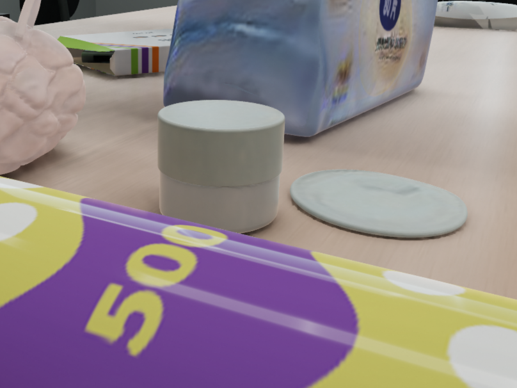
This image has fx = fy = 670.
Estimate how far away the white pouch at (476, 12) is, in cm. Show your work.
Actual size ≈ 4.1 cm
Opposite edges: (476, 28), (477, 1)
Size in pixels = √((477 − 476)² + (28 − 1)²) = 27 px
Distance = focal length × actual size ÷ size in pixels = 670 × 4.1 ÷ 27 = 101.7 cm
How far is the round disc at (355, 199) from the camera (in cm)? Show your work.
Actual size ≈ 7.7 cm
Opposite edges: (289, 189), (466, 218)
Size in pixels = √((466 − 289)² + (218 − 189)²) = 179 px
Distance = focal length × actual size ÷ size in pixels = 670 × 7.7 ÷ 179 = 28.8 cm
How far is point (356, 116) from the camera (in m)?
0.47
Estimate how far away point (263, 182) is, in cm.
27.0
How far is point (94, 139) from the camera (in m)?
0.40
